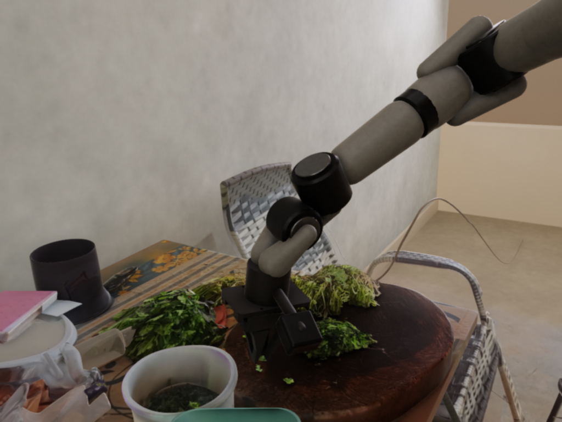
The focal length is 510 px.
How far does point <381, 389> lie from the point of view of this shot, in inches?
Roughly 28.3 inches.
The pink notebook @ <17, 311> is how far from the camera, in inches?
It's about 34.5 inches away.
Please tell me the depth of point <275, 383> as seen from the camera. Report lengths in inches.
Maybe 29.6 inches.
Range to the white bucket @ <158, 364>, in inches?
About 28.9 inches.
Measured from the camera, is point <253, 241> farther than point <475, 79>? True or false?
true
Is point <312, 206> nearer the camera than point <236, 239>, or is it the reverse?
It looks like point <312, 206> is nearer.
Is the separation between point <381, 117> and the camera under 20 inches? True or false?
false
